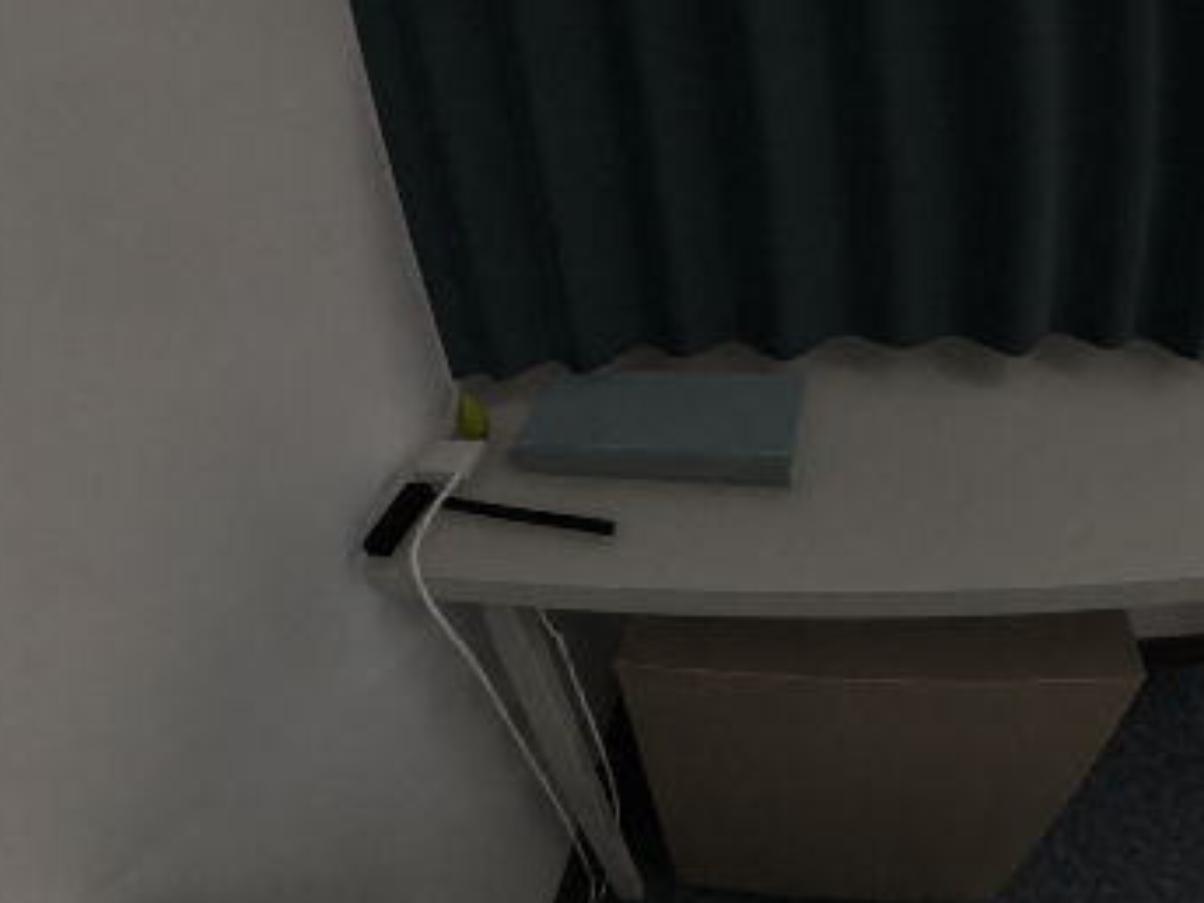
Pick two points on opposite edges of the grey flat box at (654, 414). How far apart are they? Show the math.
Real span ≈ 20.4 cm
Edges: (532, 409), (800, 420)
Span in pixels = sqrt((800 - 532)^2 + (420 - 409)^2) = 268 px
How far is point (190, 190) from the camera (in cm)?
31.5
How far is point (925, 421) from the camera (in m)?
0.49
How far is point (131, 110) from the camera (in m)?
0.27
